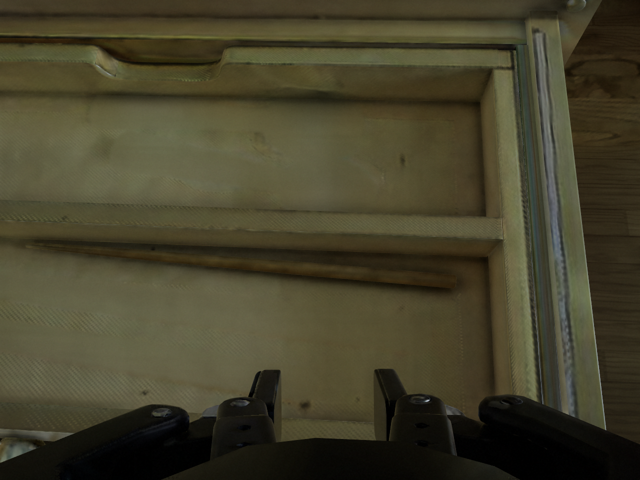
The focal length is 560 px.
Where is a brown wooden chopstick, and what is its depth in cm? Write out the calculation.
Location: (228, 262)
Edge pixels: (25, 244), (456, 281)
Size in the image = sqrt((456 - 25)**2 + (281 - 244)**2) = 433 px
True size ~ 23.0 cm
Distance = focal length * true size / size in the image = 560 * 23.0 / 433 = 29.7 cm
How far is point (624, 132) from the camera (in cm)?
119.4
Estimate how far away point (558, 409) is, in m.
0.240
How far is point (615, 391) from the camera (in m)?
1.022
